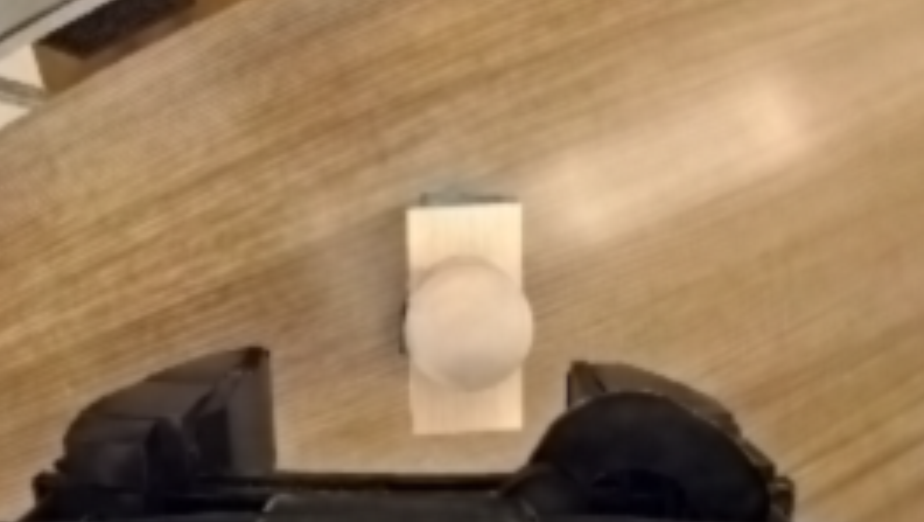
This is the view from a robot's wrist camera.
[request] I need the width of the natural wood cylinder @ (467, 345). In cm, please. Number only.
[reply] 2.8
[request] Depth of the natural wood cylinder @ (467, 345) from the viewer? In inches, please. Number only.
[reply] 6.8
